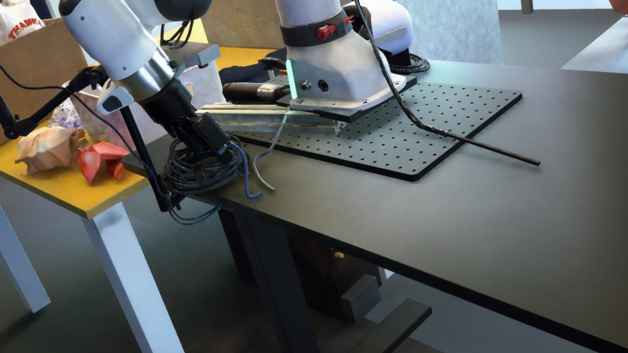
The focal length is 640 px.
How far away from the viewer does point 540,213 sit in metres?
0.797

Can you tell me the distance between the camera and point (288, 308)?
149.6 cm

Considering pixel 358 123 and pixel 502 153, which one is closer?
pixel 502 153

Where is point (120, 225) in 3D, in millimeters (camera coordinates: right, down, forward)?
(-437, 111, 1453)

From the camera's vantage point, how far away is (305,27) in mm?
1096

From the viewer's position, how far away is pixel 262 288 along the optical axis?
147.2 centimetres

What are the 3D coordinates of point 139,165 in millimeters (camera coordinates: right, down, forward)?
(-341, -21, 1251)

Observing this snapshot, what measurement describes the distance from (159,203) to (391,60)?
0.536 metres

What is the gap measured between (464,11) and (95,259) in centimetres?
185.6

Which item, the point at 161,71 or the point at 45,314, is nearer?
the point at 161,71

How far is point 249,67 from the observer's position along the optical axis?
6.118 ft

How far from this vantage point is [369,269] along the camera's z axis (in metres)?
2.106

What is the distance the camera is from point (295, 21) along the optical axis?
43.28 inches

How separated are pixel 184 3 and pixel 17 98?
129.8cm

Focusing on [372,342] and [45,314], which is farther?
[45,314]

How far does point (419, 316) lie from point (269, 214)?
105.4 cm

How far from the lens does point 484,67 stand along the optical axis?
126.7 centimetres
